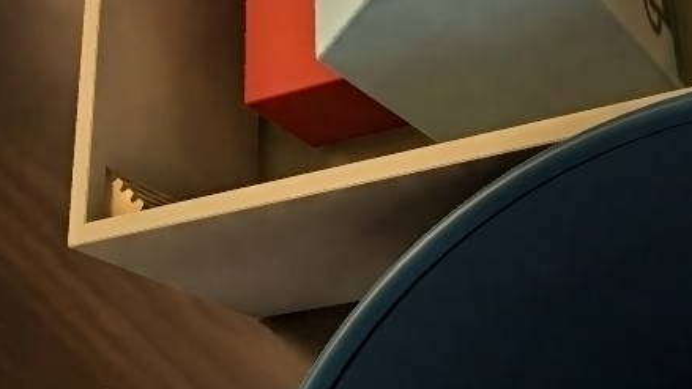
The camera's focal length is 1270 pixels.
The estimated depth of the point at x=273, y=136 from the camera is 11.3 inches.
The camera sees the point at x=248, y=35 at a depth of 10.3 inches.
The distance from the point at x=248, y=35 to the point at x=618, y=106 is 3.9 inches.
